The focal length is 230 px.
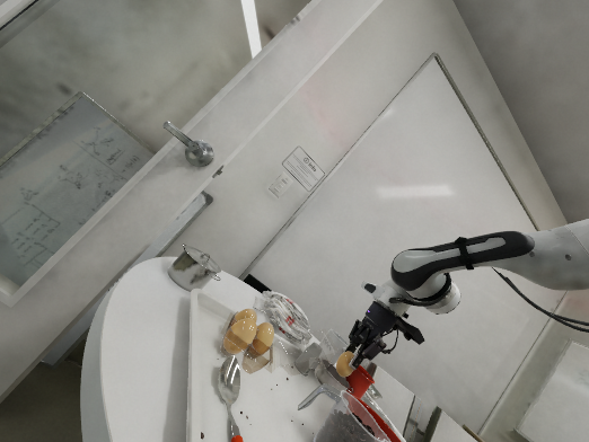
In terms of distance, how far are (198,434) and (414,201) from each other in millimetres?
1512

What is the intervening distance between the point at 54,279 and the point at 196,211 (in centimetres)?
50.2

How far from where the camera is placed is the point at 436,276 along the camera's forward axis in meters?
0.476

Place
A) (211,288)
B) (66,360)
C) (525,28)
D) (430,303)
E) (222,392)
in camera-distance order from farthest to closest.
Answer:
(525,28) > (66,360) > (211,288) > (430,303) > (222,392)

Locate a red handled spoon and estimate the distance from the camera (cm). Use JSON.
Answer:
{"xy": [225, 387], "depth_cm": 31.6}

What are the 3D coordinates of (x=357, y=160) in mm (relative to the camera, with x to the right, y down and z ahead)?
(352, -340, 1273)

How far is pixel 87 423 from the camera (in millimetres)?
203

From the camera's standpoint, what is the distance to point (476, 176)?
1.553 m

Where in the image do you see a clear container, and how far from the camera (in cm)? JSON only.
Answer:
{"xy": [345, 432], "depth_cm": 31.7}

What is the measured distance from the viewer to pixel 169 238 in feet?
3.374

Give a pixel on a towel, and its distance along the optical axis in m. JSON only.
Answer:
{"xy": [281, 298], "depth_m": 0.759}

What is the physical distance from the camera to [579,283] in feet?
1.177

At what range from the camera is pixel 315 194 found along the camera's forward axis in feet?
3.983

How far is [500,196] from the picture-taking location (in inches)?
64.69

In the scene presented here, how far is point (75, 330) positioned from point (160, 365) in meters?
0.989

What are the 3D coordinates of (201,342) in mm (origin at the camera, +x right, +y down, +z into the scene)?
(-152, 198, 374)

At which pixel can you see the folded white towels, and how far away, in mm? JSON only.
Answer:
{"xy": [292, 329], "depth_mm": 717}

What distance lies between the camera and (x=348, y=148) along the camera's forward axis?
4.132 ft

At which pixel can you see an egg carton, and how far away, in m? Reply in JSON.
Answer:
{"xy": [290, 359], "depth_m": 0.449}

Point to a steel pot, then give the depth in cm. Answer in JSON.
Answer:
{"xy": [184, 268], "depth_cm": 49.6}

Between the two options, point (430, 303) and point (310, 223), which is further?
point (310, 223)

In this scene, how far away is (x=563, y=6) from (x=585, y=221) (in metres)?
1.534

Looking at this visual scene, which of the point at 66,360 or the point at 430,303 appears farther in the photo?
the point at 66,360
